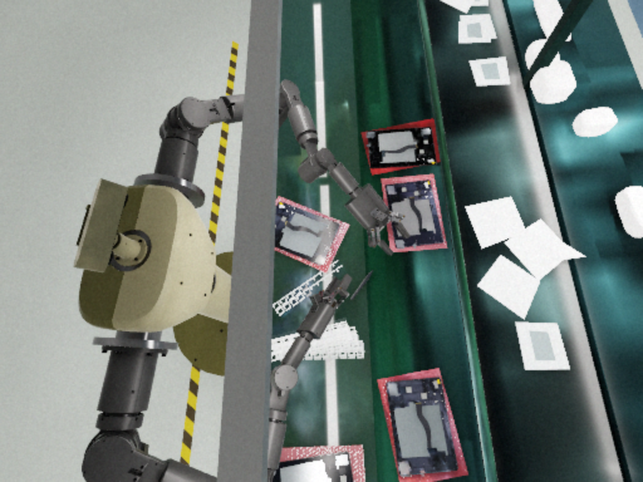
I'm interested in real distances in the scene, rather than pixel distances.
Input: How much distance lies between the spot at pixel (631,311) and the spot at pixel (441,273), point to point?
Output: 58 centimetres
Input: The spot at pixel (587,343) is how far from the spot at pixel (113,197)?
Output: 132 centimetres
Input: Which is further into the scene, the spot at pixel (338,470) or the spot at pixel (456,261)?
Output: the spot at pixel (456,261)
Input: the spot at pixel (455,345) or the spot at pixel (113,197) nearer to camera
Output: the spot at pixel (113,197)
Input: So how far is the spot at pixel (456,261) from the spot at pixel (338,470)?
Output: 73 centimetres
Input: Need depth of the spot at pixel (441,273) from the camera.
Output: 118 centimetres
